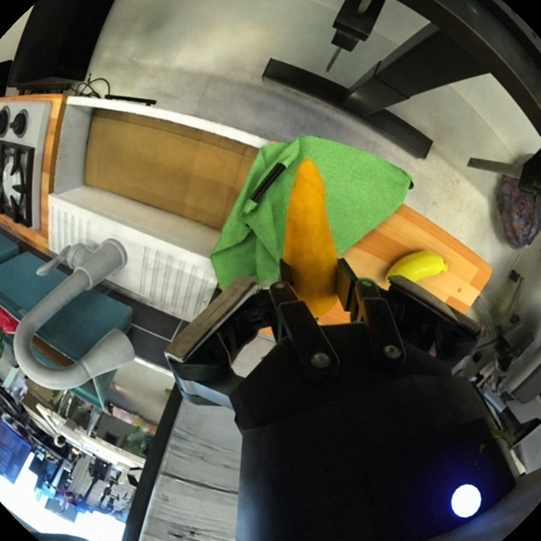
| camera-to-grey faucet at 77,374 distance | 151 millimeters |
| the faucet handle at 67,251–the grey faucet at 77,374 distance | 191 millimeters |
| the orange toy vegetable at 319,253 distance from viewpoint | 148 millimeters |
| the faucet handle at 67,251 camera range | 254 millimeters |
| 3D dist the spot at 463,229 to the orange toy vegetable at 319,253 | 1051 millimeters |
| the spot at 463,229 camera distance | 814 millimeters |
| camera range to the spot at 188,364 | 77 millimeters |
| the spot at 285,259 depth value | 160 millimeters |
